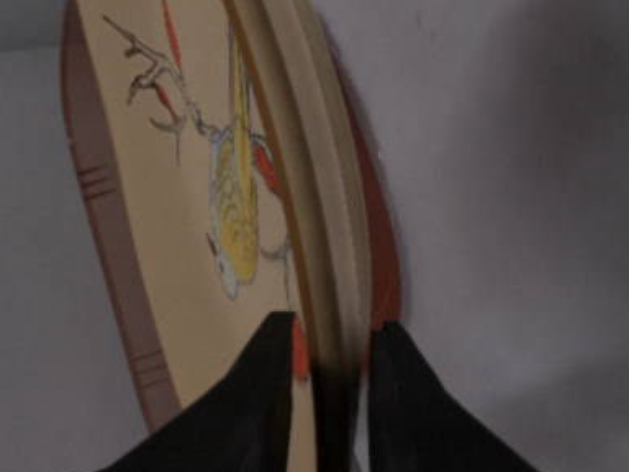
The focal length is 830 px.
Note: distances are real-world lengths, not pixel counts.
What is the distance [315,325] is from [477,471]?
0.038 meters

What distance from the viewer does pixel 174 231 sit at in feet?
0.936

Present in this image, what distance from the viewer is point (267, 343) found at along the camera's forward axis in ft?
0.414

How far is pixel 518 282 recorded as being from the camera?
0.487 metres

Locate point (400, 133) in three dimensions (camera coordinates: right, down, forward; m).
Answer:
(0.060, -0.071, 0.570)

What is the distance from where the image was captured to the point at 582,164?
1.366ft

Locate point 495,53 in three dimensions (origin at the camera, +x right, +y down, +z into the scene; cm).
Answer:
(10.2, -10.3, 45.8)

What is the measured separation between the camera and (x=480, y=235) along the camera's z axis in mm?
511

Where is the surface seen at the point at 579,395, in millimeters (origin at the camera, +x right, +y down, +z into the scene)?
(147, 89, 460)

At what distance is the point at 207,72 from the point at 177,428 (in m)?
0.131

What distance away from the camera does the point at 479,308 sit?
531 mm

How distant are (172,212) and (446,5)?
27.4 centimetres

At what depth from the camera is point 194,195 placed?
0.265m

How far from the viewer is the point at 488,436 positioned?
0.304ft

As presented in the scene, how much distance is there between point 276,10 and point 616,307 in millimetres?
344

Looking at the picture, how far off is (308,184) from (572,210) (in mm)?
348

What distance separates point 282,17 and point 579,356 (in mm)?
376

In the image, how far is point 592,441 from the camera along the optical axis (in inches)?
18.08
